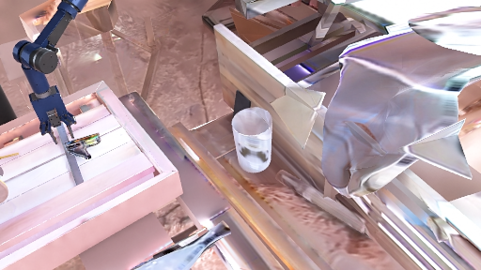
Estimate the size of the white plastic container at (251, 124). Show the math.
Physical size ≈ 21.5 cm
Edges: (252, 108), (252, 172)
Size in pixels = 172 - 108 = 64 px
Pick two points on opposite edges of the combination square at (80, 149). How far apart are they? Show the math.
Physical size ≈ 10.5 cm
Edges: (65, 155), (99, 143)
Size in pixels = sqrt((99 - 65)^2 + (155 - 143)^2) = 36 px
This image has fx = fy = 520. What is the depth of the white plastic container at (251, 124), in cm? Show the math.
Distance from the camera = focal length * physical size / size in pixels = 520 * 21.5 / 64 = 174.7 cm
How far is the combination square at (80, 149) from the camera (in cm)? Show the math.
Distance from the camera = focal length * physical size / size in pixels = 520 * 10.5 / 36 = 151.7 cm
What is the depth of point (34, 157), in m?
1.589
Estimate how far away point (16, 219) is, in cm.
139.2
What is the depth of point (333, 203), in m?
1.605
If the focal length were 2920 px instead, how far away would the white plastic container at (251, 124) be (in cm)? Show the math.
Distance from the camera = focal length * physical size / size in pixels = 2920 * 21.5 / 64 = 980.9 cm
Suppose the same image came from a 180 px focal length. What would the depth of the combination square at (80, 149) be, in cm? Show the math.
Distance from the camera = focal length * physical size / size in pixels = 180 * 10.5 / 36 = 52.5 cm
